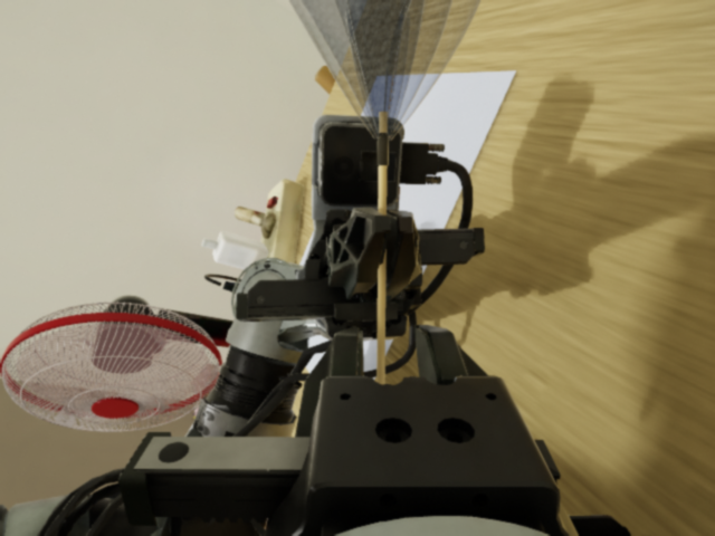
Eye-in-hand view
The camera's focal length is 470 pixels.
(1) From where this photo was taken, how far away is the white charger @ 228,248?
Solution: Its depth is about 55.1 centimeters.
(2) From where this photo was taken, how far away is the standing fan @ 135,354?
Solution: Its depth is about 91.6 centimeters.
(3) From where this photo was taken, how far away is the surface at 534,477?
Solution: Its depth is about 6.6 centimeters.
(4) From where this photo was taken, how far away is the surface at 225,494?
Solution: Its depth is about 8.5 centimeters.
